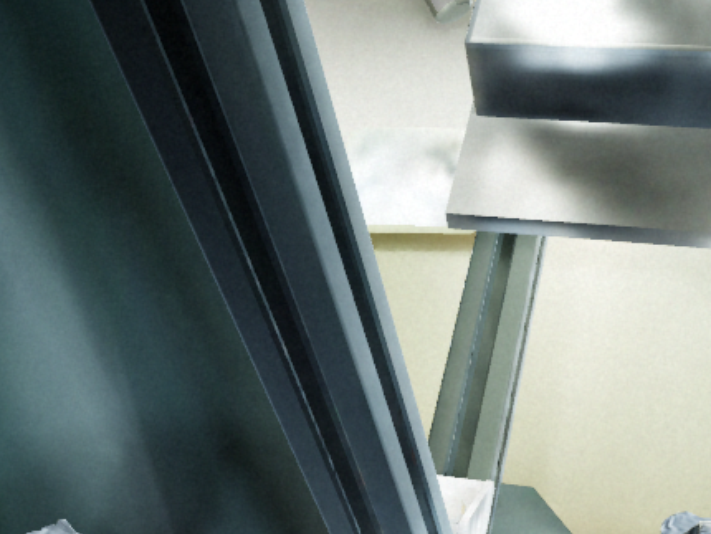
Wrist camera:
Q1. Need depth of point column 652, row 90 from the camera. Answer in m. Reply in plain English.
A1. Relative to the camera, point column 652, row 90 sits at a depth of 0.398 meters.

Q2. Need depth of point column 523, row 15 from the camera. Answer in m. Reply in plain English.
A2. Relative to the camera, point column 523, row 15 sits at a depth of 0.403 meters.

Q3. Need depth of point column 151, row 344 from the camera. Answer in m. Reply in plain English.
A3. Relative to the camera, point column 151, row 344 sits at a depth of 0.245 meters.

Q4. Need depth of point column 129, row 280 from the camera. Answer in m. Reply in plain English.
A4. Relative to the camera, point column 129, row 280 sits at a depth of 0.233 meters.

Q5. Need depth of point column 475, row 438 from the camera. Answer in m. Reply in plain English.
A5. Relative to the camera, point column 475, row 438 sits at a depth of 0.363 meters.

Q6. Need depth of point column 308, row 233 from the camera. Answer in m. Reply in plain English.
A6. Relative to the camera, point column 308, row 233 sits at a depth of 0.189 meters.

